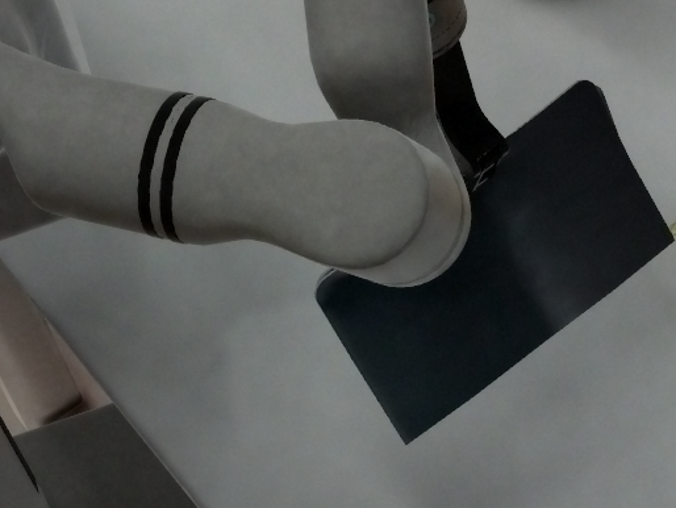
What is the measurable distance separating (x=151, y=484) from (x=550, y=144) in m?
0.819

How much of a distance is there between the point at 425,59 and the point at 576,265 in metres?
0.384

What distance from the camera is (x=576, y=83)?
1554 mm

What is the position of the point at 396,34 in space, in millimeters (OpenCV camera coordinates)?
(27, -101, 1226)

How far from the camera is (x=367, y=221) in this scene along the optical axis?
1174 mm

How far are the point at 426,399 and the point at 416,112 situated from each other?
1.190 feet

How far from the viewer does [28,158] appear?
1257mm

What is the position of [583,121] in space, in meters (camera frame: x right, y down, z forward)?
(0.145, -0.078, 1.567)

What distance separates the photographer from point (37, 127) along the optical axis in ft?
4.116

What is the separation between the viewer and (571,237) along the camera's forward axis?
158.9cm

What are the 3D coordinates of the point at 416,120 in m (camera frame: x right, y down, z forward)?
(0.037, -0.063, 1.253)

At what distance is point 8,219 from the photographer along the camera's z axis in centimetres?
161.1

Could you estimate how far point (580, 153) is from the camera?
1574 millimetres

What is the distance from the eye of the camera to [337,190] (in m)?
1.179

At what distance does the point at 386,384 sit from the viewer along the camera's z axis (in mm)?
1565
